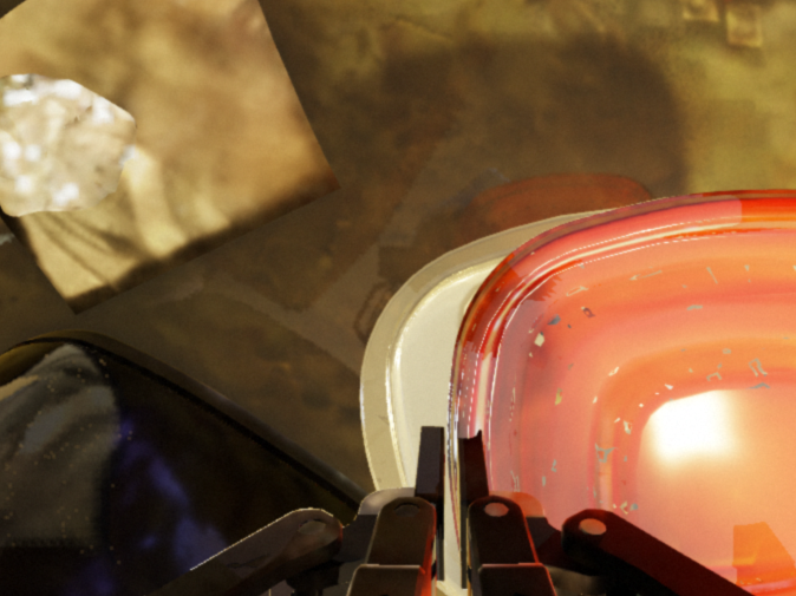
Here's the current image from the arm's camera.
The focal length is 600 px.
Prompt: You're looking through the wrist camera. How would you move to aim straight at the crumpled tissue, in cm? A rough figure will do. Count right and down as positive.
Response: -17, -9

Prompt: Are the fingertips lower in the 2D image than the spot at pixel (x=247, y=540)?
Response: no

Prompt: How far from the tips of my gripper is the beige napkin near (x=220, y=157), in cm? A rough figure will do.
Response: 19

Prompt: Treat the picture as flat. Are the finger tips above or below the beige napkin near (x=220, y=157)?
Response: below

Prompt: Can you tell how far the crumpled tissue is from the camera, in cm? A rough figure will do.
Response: 25

